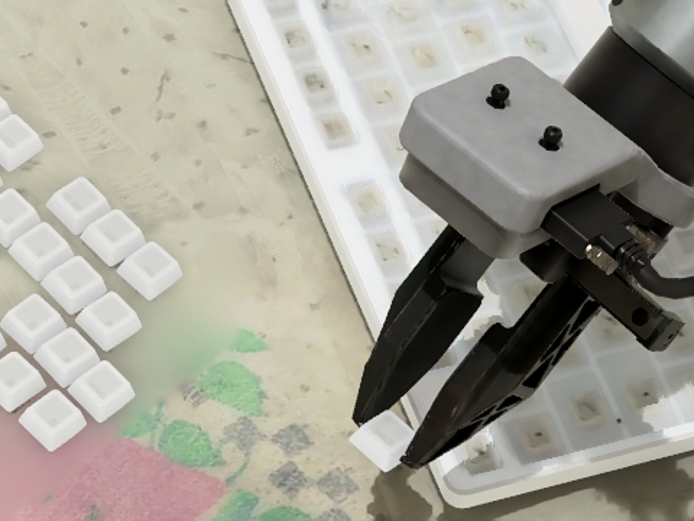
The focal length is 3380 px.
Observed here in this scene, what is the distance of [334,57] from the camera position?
1.129 meters

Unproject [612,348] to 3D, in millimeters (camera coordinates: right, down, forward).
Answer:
(85, 28, 1085)

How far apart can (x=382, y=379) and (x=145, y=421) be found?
0.101 metres

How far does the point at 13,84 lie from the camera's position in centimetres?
114.2

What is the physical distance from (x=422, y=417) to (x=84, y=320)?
117mm

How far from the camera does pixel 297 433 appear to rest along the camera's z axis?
1077 millimetres

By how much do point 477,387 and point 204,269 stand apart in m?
0.144

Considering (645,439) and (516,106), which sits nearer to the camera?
(516,106)

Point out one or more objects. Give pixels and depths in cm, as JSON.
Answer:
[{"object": "white keycap", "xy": [392, 445], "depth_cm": 101.4}]

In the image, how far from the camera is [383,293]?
1080 millimetres

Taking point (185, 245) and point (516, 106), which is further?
point (185, 245)

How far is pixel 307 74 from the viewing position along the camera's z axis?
1.126m

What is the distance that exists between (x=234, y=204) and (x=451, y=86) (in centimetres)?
19.5

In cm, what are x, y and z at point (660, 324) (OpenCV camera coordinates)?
(8.9, 1.8, 96.6)

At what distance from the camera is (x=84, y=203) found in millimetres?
1111

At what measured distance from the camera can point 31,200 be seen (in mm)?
1118

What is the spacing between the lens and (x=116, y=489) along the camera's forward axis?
1.063 meters

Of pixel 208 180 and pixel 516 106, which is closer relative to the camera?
pixel 516 106
